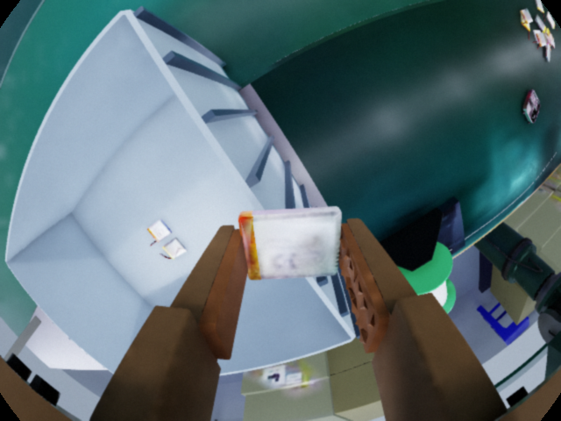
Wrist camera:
1. does the battery seen at [290, 251] sit further than 30 millimeters away from the lens
Write 1 for yes and 0 for no.
1
2. Where along the depth axis is the spot at [496, 63], counting from the camera?
153 millimeters
3. Estimate the distance from the camera to the spot at [199, 397].
28 millimeters
